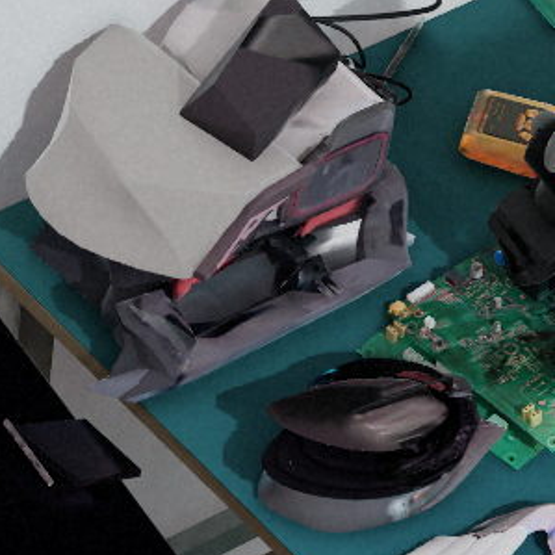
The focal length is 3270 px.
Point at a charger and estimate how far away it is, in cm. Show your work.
Position in the image: (266, 58)
Edges: (229, 50), (301, 109)
Size in pixels = √((301 - 229)² + (109 - 50)²) = 93 px
Actual size ≈ 7.7 cm
Depth = focal length × actual size / size in pixels = 3270 × 7.7 / 93 = 270.7 cm
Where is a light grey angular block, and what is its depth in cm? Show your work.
Position in the image: (154, 205)
Edges: (63, 105), (247, 244)
Size in pixels = √((247 - 63)² + (244 - 105)²) = 231 px
Actual size ≈ 18.8 cm
Depth = focal length × actual size / size in pixels = 3270 × 18.8 / 231 = 266.1 cm
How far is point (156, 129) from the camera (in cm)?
257.3
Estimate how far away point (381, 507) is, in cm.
253.7
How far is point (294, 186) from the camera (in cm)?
255.3
